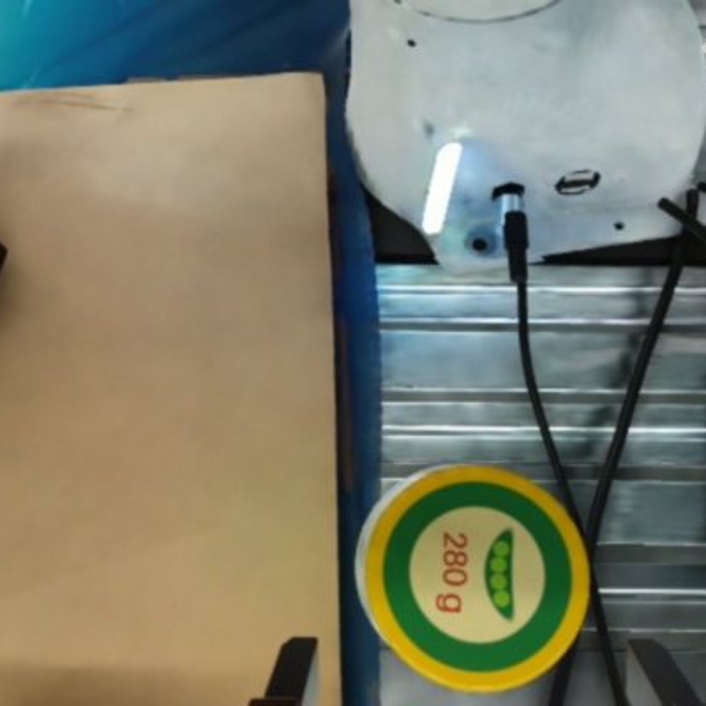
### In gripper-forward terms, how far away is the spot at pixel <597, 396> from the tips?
Approximately 19.6 cm.

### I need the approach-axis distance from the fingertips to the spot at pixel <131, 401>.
Close to 17.1 cm.

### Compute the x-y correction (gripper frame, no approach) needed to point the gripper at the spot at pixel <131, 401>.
Shift 16.4 cm left and 4.6 cm up.

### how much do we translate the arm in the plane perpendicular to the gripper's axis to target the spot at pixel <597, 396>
Adjust 7.6 cm right and 4.5 cm up.

